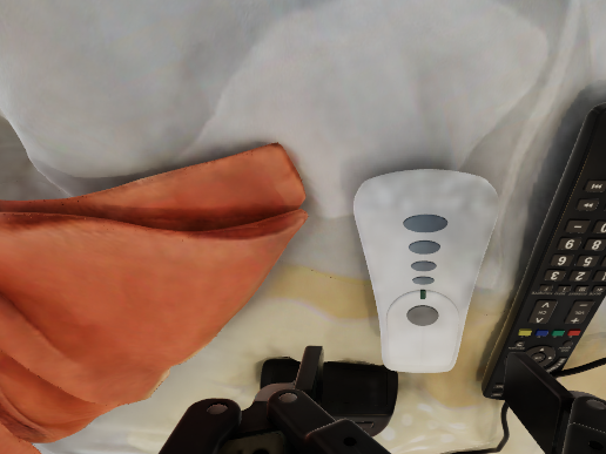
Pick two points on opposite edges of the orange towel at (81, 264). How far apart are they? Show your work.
Actual size ≈ 11.9 cm
Edges: (33, 200), (167, 377)
Apparent size = sqrt((167 - 33)^2 + (377 - 200)^2) = 222 px
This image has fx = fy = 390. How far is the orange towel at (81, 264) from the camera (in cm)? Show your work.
Depth = focal length * actual size / apparent size = 390 * 11.9 / 222 = 20.9 cm
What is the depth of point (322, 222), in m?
0.204
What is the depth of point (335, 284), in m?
0.229
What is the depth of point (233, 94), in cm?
16.2
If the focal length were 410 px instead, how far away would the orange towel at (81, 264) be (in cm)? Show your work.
Depth = focal length * actual size / apparent size = 410 * 11.9 / 222 = 22.0 cm
